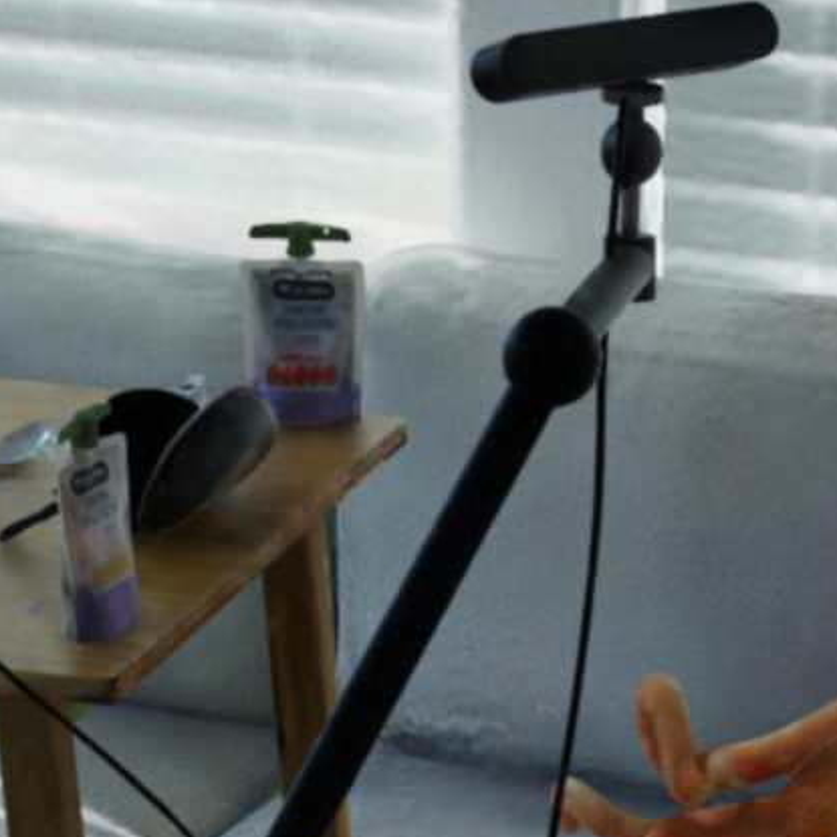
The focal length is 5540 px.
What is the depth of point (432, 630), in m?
2.604
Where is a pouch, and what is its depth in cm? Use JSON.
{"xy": [321, 331], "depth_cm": 352.1}
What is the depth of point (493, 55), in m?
2.763
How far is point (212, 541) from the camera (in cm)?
332.9
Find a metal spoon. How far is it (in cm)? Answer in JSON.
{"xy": [23, 438], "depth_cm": 348.1}
